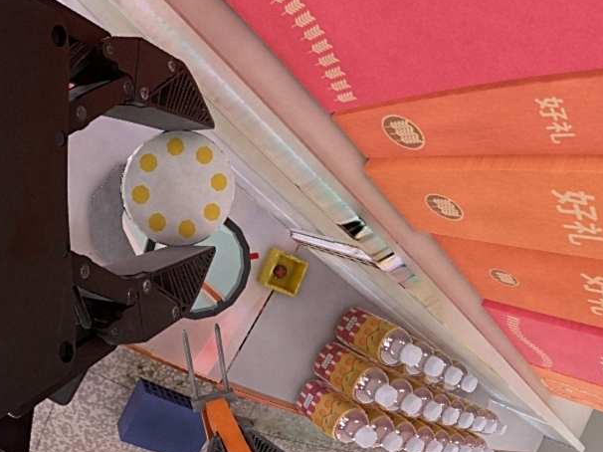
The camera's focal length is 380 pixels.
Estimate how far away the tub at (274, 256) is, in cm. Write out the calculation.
Real span ≈ 6.8 cm
Edges: (262, 263), (301, 280)
Span in the image = √((301 - 262)² + (280 - 263)²) = 43 px
Depth = focal length × real span / span in the image = 380 × 6.8 / 43 = 60.1 cm
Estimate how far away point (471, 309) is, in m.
0.623
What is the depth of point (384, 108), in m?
0.355
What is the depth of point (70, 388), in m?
1.108
